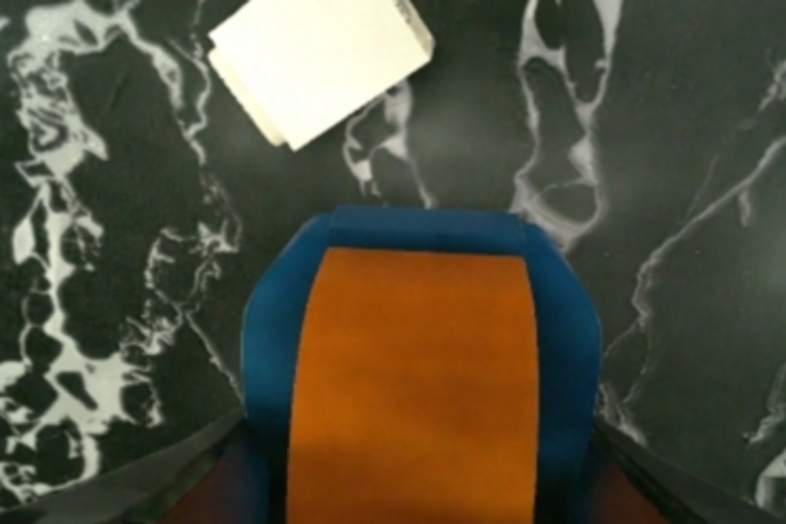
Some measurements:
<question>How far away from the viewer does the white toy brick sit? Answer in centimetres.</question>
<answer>15.4</answer>
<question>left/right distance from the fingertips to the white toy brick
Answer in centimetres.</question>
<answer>left by 2.9</answer>
